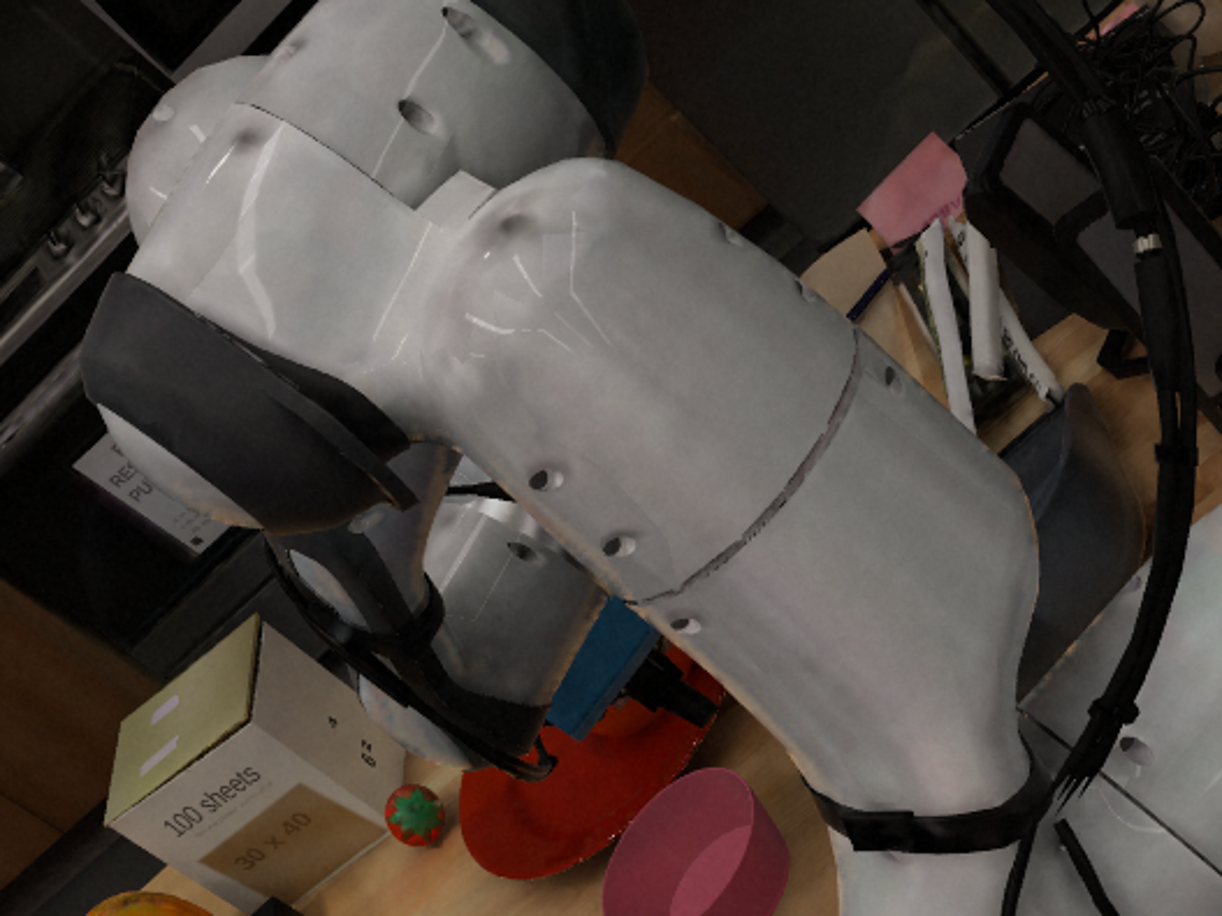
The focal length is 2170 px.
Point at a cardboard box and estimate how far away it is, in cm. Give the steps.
Location: (263, 835)
Opposite edges: (166, 686), (331, 876)
Apparent size = √((331 - 166)² + (876 - 686)²) = 252 px
Actual size ≈ 19.3 cm
Distance = focal length × actual size / apparent size = 2170 × 19.3 / 252 = 166.2 cm
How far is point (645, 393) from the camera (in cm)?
60.4
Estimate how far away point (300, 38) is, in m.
0.671
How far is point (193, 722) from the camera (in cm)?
159.7
